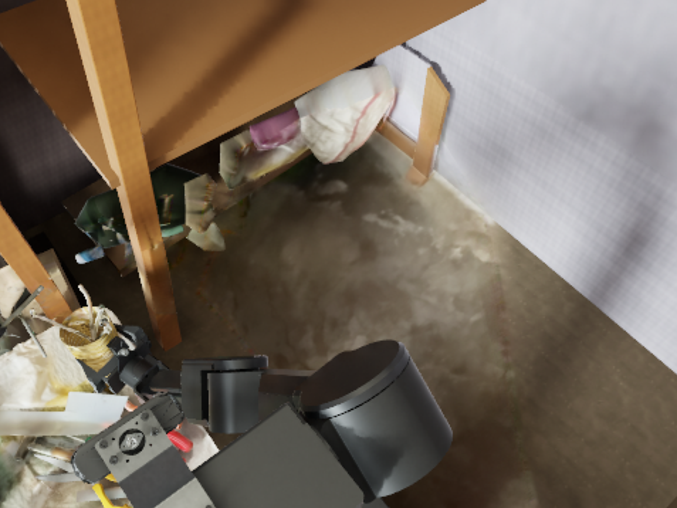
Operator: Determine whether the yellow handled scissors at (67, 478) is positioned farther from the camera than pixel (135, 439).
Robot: Yes.
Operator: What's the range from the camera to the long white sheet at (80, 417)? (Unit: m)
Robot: 1.22m.
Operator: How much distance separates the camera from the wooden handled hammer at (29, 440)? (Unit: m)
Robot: 1.19m.
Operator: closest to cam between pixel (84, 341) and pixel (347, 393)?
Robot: Pixel (347, 393).
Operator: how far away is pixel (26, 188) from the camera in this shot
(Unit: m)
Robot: 1.77m.
